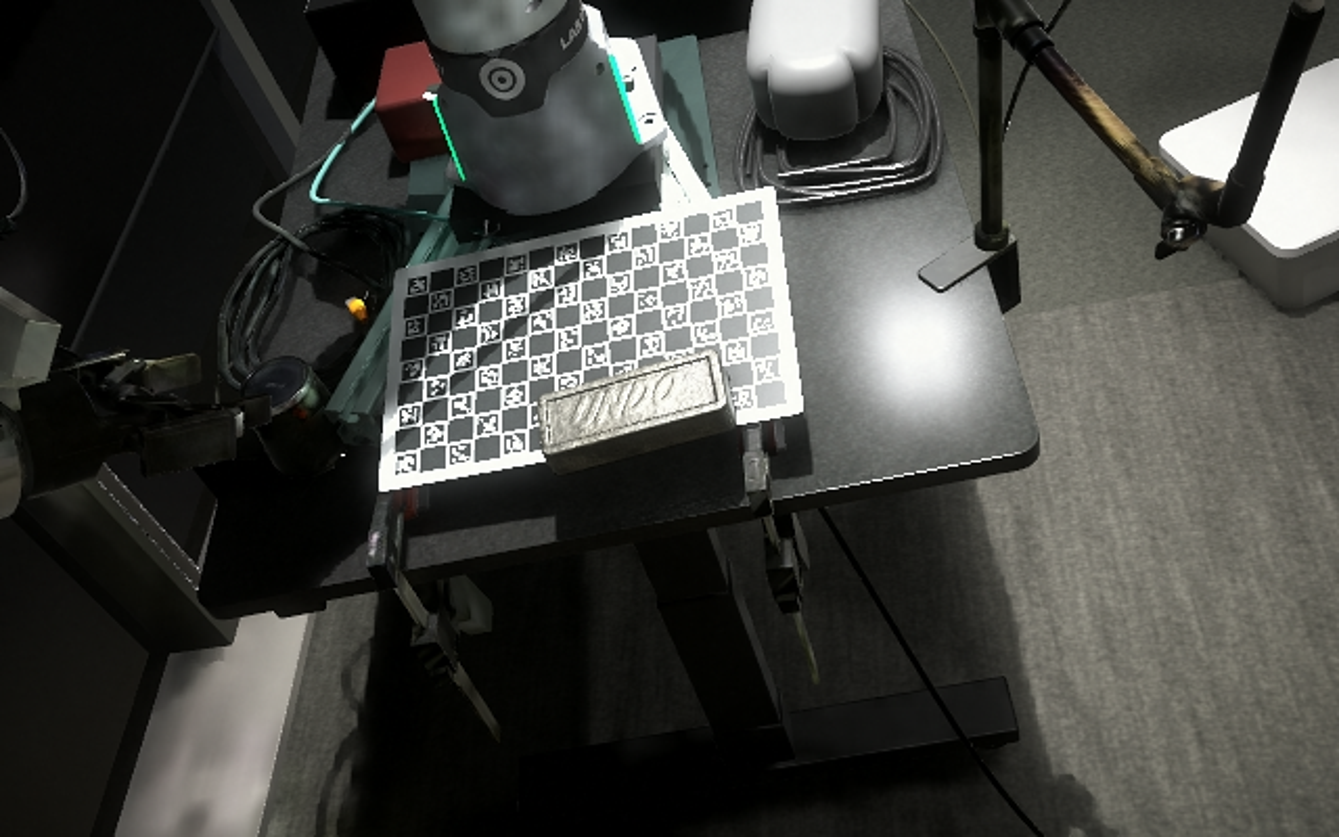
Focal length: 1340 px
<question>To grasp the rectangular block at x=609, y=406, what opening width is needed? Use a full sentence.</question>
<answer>The real width of the rectangular block at x=609, y=406 is roughly 2.2 in.</answer>
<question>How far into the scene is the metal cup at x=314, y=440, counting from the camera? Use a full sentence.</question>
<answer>The metal cup at x=314, y=440 sits 39.2 in from the camera.</answer>
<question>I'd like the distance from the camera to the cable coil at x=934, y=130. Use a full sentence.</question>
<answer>The cable coil at x=934, y=130 sits 43.1 in from the camera.</answer>
